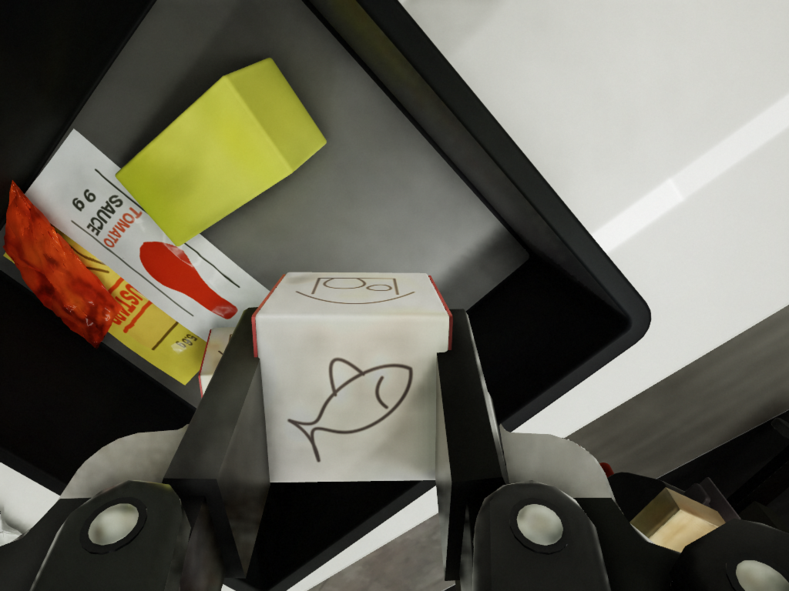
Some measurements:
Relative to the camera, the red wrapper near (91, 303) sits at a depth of 17.4 cm.
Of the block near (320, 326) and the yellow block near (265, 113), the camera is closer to the block.
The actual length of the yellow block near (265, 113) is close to 6.4 cm.
